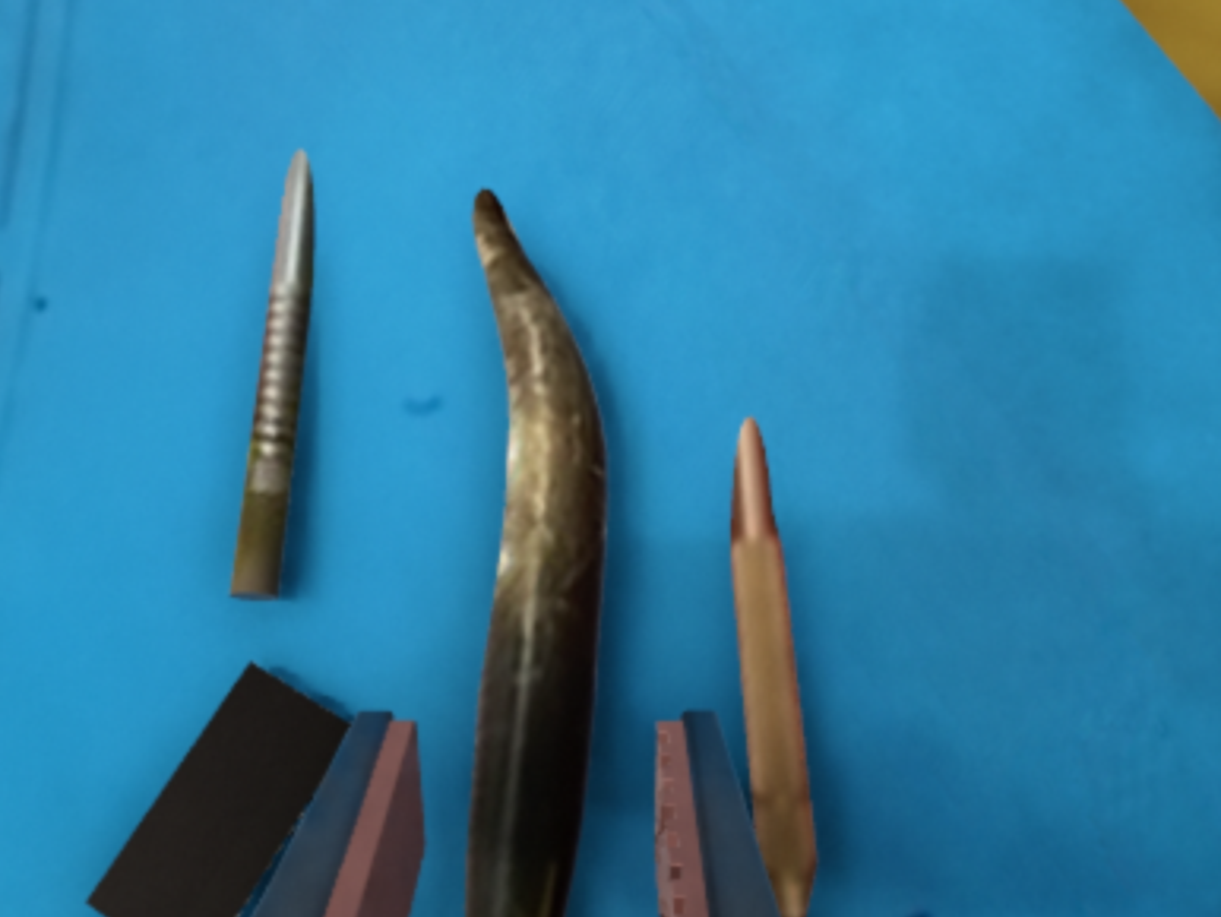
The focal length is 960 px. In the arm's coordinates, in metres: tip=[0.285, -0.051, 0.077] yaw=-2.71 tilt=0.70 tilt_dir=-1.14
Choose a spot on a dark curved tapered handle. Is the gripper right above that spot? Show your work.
Dark curved tapered handle: pixel (526, 842)
Where the gripper would land: (545, 789)
Gap right in the picture ≈ -0.002 m
Gap up in the picture ≈ -0.007 m
Picture right, in the arm's axes = (cos(yaw), sin(yaw)) = (cos(-2.71), sin(-2.71)) = (-0.908, -0.418)
Picture up, in the arm's axes = (-sin(yaw), cos(yaw)) = (0.418, -0.908)
Move = gap right * picture right + gap up * picture up = -0.002 * (-0.908, -0.418) + (-0.007) * (0.418, -0.908) = (-0.001, 0.007) m
Goal = tip + move = (0.285, -0.051) + (-0.001, 0.007) = (0.284, -0.044) m
Distance to move = sqrt((-0.001)^2 + 0.007^2) = 0.007 m
Lined up (within 0.02 m)? 0.007 < 0.02, so yes
